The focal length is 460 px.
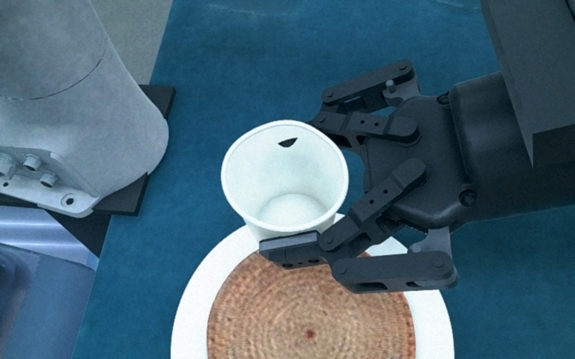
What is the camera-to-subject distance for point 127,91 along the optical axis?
44.8 centimetres

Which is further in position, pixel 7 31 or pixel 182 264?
pixel 182 264

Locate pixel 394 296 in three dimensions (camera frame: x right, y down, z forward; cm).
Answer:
(8.1, 8.9, 35.3)

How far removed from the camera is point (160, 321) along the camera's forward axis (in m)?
0.42

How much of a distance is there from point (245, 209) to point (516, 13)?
193mm

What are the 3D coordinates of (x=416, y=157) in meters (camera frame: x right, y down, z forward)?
(0.069, -0.012, 0.249)

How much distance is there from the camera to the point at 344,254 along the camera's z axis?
0.24 metres

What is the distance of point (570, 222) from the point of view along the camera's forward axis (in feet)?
1.49

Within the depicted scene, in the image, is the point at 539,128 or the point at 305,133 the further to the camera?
the point at 305,133

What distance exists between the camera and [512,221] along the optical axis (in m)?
0.46

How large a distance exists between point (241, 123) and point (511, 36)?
38.4 centimetres

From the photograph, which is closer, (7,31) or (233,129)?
(7,31)

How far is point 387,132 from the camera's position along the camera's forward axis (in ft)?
0.83

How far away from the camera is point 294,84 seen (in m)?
0.56

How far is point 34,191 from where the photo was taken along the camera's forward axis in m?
0.49

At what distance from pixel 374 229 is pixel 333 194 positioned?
0.193 ft

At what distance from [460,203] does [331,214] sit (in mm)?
65
